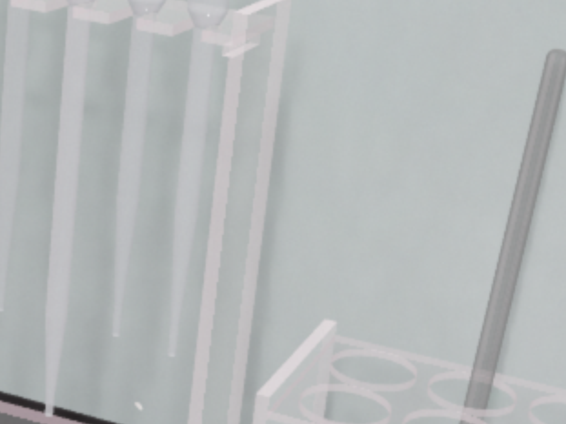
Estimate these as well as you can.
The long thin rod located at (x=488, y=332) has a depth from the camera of 54 cm.
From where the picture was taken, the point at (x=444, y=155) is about 56 cm away.
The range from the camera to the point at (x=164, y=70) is 59 cm.
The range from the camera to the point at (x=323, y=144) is 58 cm.
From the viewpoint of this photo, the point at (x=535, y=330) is 57 cm away.
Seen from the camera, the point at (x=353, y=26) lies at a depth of 56 cm.
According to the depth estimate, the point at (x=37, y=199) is 62 cm from the camera.
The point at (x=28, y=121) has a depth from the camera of 61 cm.
